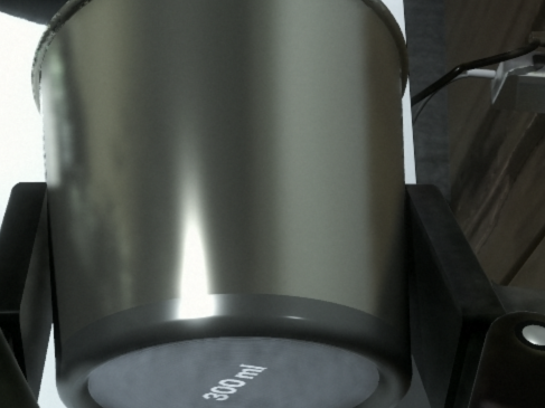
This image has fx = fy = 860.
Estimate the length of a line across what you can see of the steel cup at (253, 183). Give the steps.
Real size ≈ 5.8 cm
Opposite edges: (47, 186), (405, 181)
Apparent size = √((405 − 47)² + (186 − 181)²) = 358 px
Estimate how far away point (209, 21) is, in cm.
13.4
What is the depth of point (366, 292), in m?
0.121
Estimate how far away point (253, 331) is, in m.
0.113
